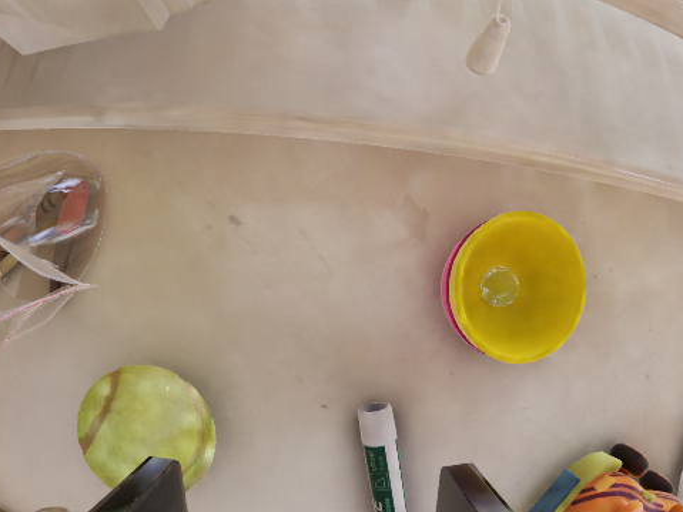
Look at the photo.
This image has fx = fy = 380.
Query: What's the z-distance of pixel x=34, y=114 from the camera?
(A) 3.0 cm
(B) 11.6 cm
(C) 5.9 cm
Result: (B)
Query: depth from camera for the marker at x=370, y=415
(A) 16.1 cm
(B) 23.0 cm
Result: (A)
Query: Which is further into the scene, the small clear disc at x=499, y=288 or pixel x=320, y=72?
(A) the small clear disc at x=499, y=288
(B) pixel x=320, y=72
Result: (A)
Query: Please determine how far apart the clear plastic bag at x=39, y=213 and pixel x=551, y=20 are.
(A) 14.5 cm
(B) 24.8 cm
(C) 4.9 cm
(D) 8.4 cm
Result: (B)
